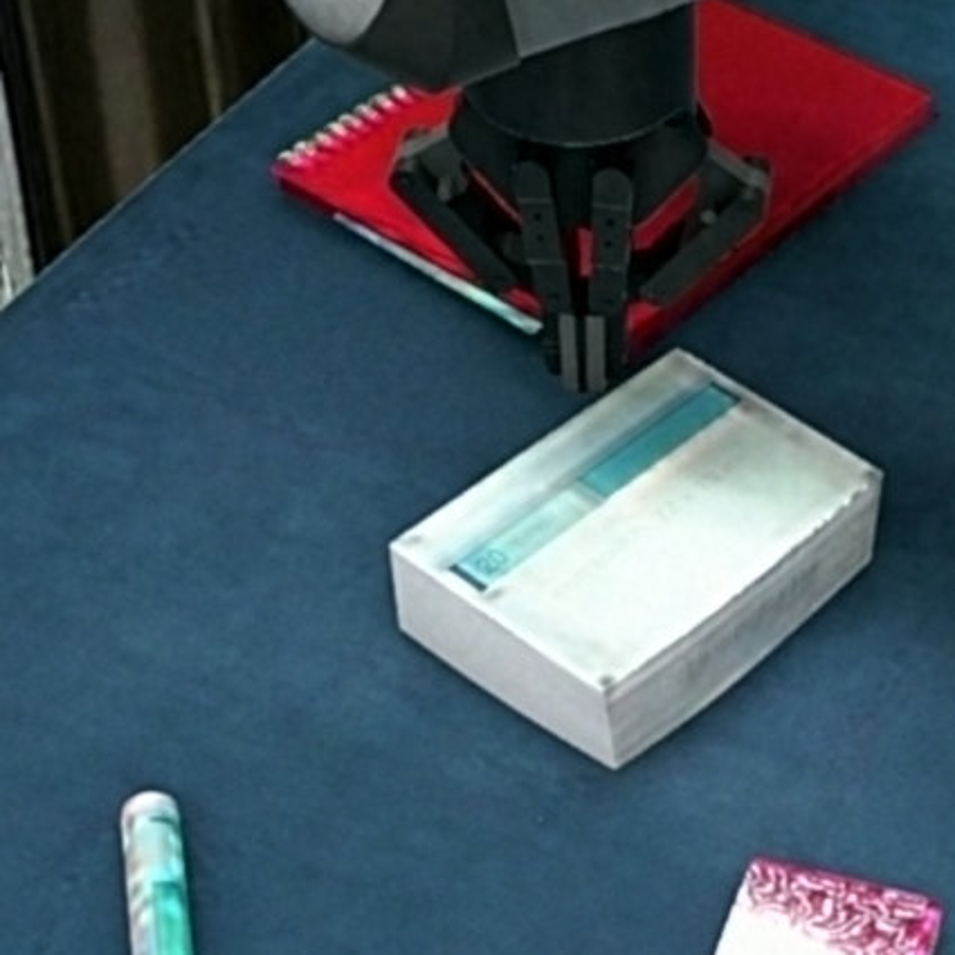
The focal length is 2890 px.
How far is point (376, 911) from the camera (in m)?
0.870
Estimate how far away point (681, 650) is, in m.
0.911
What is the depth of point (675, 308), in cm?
108.2
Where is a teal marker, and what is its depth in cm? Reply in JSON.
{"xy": [167, 906], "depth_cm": 84.5}
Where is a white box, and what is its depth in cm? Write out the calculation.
Pixel: (661, 583)
Endpoints: (472, 678), (819, 434)
Size in the image = √((819 - 472)² + (678 - 434)²) = 424 px
True size ≈ 14.3 cm
Depth = focal length · true size / size in the image = 2890 · 14.3 / 424 = 97.5 cm
